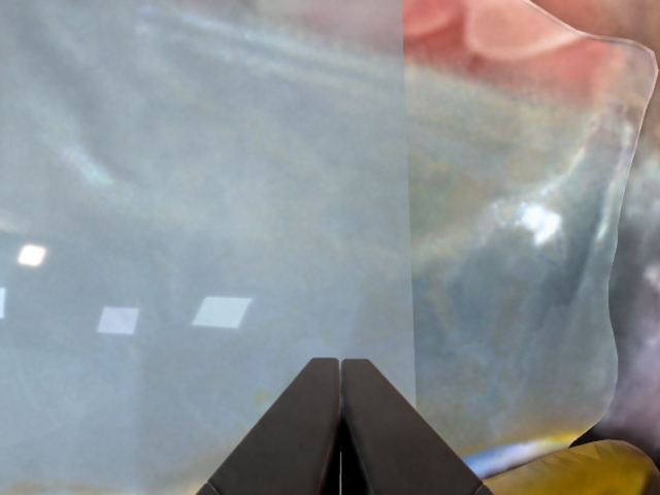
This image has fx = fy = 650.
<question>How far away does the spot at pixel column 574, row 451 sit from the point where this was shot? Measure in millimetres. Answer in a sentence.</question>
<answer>The camera is 180 millimeters from the spot at pixel column 574, row 451.</answer>
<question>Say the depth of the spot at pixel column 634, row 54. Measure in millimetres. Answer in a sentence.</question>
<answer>I'd say 169 millimeters.</answer>
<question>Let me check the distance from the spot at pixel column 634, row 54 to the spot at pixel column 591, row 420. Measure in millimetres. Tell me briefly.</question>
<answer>~100 millimeters</answer>
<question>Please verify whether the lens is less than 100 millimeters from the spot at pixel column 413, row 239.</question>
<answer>No</answer>
